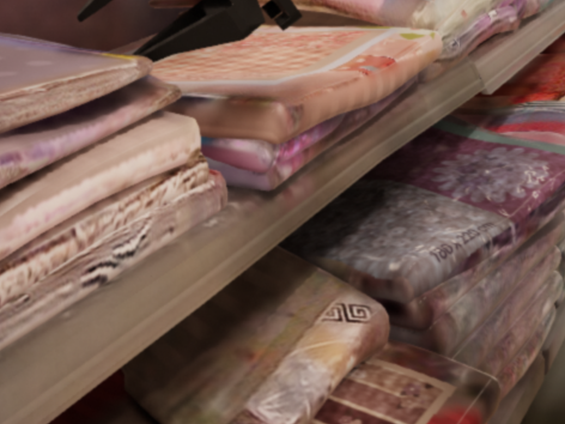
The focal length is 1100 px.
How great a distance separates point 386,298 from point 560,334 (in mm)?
397

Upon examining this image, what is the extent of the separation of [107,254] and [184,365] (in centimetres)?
31.3

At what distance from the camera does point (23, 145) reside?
50.9 cm

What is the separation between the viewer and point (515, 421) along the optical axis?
109.9 centimetres

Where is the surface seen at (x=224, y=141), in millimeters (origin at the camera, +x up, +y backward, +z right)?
(45, -708, -37)

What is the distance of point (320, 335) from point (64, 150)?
1.303 ft

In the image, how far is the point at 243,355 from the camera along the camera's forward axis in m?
0.87

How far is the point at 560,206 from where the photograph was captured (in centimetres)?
116.4

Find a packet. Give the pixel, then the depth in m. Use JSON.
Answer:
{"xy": [433, 304], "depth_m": 0.953}

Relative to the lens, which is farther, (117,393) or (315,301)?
(315,301)

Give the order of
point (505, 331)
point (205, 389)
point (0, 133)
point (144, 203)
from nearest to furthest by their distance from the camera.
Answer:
point (0, 133)
point (144, 203)
point (205, 389)
point (505, 331)

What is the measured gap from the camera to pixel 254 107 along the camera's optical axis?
2.273 ft

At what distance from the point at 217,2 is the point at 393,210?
1.528 feet

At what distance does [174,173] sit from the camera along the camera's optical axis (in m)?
0.63

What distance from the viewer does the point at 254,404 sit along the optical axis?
83.0 cm

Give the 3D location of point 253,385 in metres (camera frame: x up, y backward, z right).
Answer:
(-0.133, -0.848, -0.023)

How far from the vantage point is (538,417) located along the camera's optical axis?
1324 mm

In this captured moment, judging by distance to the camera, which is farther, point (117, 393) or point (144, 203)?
point (117, 393)
